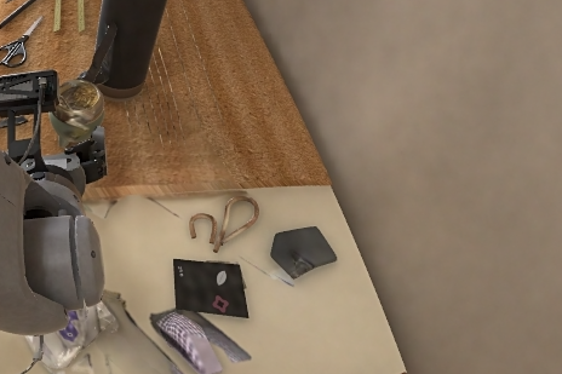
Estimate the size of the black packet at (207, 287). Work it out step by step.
Real size ≈ 9.8 cm
Opposite edges: (174, 285), (244, 291)
Size in pixels = √((244 - 174)² + (291 - 285)²) = 70 px
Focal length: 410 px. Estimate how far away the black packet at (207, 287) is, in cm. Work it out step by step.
Distance = focal length · real size / size in pixels = 410 · 9.8 / 70 = 57.4 cm
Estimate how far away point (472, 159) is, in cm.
51.0
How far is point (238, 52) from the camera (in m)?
0.831
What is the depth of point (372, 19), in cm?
63.7
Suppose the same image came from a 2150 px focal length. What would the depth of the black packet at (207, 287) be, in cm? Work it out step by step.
Distance = focal length · real size / size in pixels = 2150 · 9.8 / 70 = 301.0 cm
